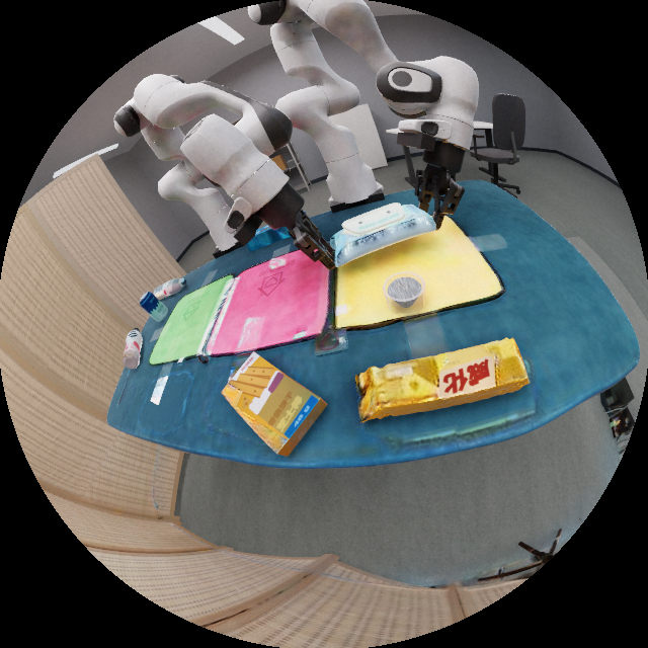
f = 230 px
The green mat @ (194, 338) lies at roughly 498 millimetres from the camera.
The range from the camera to the pink mat @ (264, 320) is 432 millimetres.
Weighing the surface at (269, 572) against the light blue wet wipes pack @ (405, 223) for camera distance, the nearer is the light blue wet wipes pack @ (405, 223).
The orange snack box @ (288, 417) sits 259 millimetres from the camera.
Looking through the camera, the yellow biscuit pack @ (377, 398) is about 225 millimetres away.
Looking at the surface at (240, 264) and the surface at (433, 365), the camera sits closer to the surface at (433, 365).
Of the surface at (418, 374) and the surface at (506, 244), the shallower in depth is the surface at (418, 374).
